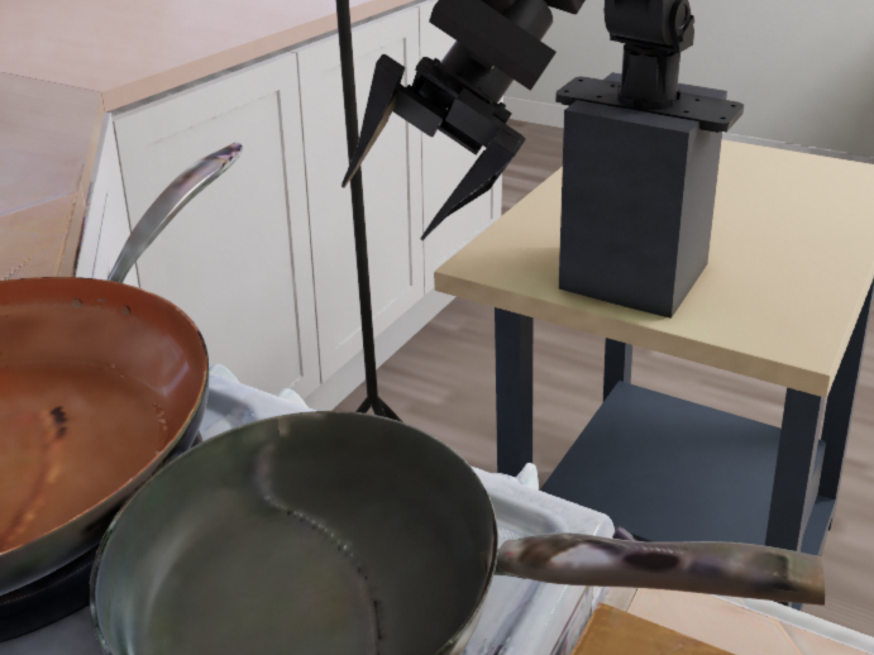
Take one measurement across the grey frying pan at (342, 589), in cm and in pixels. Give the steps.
Physical size ≈ 35.4 cm
Edge pixels: (96, 551), (799, 551)
Apparent size = 799 - 96 = 703 px
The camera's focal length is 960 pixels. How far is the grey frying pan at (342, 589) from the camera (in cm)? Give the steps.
Depth = focal length * physical size / apparent size = 960 * 35.4 / 703 = 48.3 cm
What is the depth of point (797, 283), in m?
1.149
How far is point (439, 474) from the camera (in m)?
0.561
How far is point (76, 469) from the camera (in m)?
0.603
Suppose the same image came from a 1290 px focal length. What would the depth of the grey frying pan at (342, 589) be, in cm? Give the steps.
Depth = focal length * physical size / apparent size = 1290 * 35.4 / 703 = 65.0 cm
